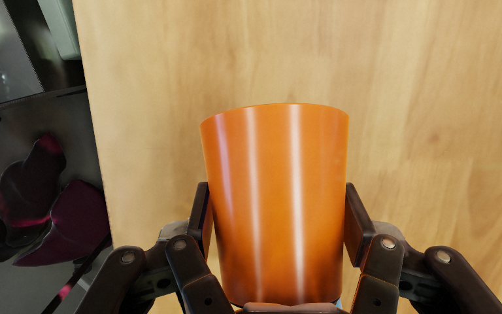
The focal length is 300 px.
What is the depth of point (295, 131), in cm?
12.0
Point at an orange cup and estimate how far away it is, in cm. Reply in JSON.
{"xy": [268, 161], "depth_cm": 12.0}
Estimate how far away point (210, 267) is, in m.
0.340
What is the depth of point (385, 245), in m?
0.115
